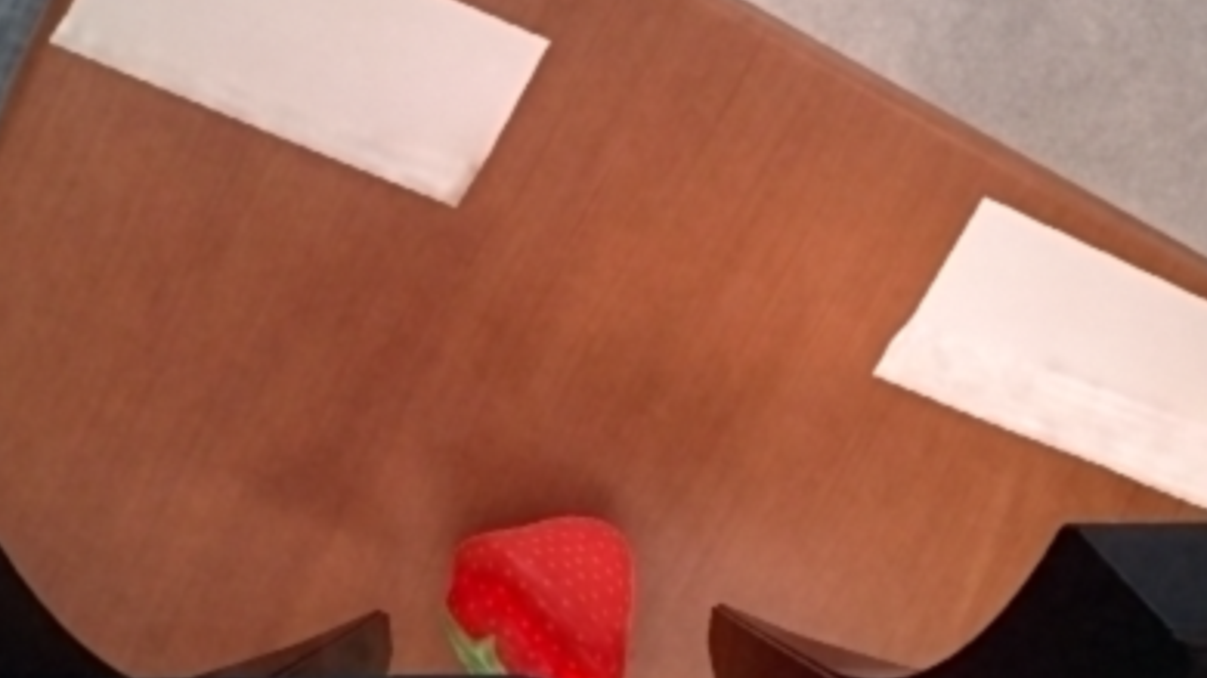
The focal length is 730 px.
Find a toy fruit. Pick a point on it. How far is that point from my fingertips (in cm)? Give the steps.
Where the fingertips would meet: pixel (551, 625), depth ≈ 15.1 cm
Toy fruit: pixel (506, 583), depth ≈ 13.9 cm
Forward = object depth − fingertip depth = 13.9 − 15.1 = -1.2 cm
Right of the fingertips ≈ -0.8 cm
Down from the fingertips ≈ -1.4 cm
Distance = √(forward² + right² + down²) = √((-1.2)² + (-0.8)² + (-1.4)²) = 2.0 cm
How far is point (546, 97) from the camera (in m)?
0.16
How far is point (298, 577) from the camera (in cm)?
16.9
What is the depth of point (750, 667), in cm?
12.3
